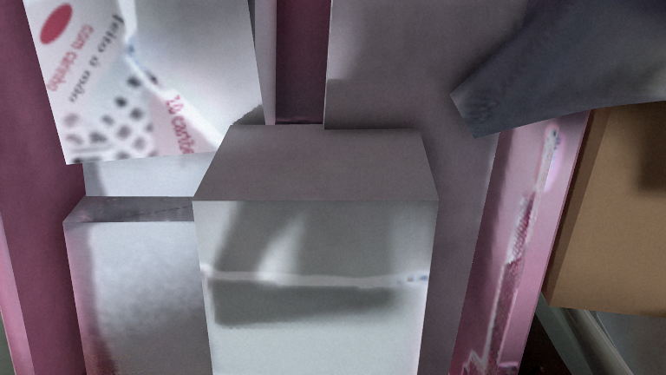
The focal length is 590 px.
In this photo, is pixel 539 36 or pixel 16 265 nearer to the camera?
pixel 539 36

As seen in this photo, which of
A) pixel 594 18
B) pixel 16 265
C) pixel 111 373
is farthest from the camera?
pixel 111 373

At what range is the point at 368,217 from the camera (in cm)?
11.8

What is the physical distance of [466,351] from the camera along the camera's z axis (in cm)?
20.4

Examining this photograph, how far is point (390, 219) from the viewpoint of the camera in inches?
4.63

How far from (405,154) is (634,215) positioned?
0.07 m

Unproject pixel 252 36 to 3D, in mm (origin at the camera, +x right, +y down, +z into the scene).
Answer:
(-20, -37, 146)

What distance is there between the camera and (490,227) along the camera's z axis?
184mm

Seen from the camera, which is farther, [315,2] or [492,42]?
[315,2]

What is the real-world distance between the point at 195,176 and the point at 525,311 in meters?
0.10

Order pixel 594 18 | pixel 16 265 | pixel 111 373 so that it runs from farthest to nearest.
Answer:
pixel 111 373 → pixel 16 265 → pixel 594 18

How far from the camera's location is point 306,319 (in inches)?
5.10

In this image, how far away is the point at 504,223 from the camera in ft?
0.58

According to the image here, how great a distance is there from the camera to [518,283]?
16.9cm

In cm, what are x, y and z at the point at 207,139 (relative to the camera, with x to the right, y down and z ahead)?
(-3.3, -1.3, 15.7)

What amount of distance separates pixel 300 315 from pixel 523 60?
0.240 feet

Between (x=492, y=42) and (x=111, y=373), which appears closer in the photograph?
(x=492, y=42)

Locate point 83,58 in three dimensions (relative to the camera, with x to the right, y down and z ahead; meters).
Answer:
(-0.062, -0.032, 0.148)

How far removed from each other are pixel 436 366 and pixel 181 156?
101 mm

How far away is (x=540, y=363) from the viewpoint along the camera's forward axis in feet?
0.67

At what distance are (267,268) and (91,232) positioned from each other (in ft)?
0.26

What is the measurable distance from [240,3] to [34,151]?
0.08 m

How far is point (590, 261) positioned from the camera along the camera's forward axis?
17.3 cm
